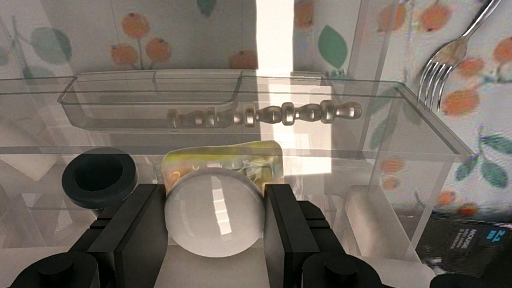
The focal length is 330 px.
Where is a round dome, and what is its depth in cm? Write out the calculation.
Pixel: (216, 197)
Opposite edges: (164, 212), (264, 212)
Apparent span = 264 - 164 = 100 px
Physical span ~ 2.9 cm
Distance = focal length * physical span / apparent span = 330 * 2.9 / 100 = 9.6 cm
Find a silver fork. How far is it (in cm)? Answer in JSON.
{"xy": [454, 50], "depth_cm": 25.8}
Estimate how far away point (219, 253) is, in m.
0.100
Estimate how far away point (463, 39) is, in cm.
25.6
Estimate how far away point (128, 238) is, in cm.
6.5
